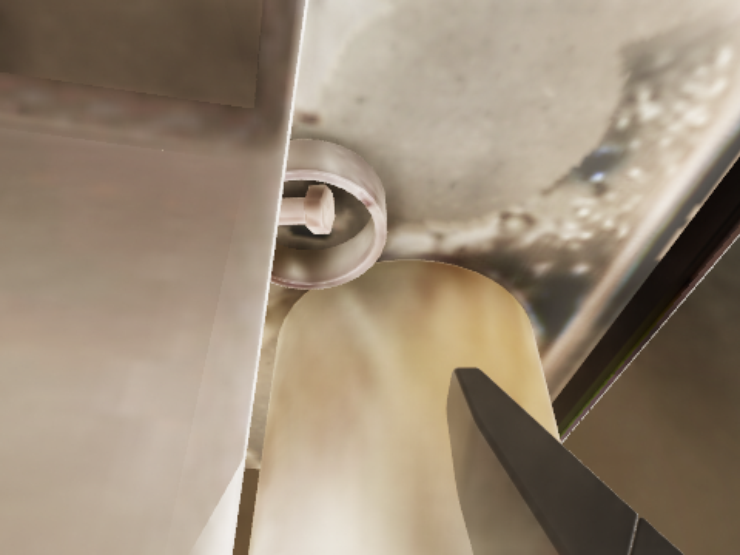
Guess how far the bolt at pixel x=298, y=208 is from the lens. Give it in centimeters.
13.8 centimeters
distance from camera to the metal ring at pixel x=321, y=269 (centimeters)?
15.1 centimeters
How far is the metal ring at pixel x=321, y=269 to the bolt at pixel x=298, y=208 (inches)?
0.8 inches
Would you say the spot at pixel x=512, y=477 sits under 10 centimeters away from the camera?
yes
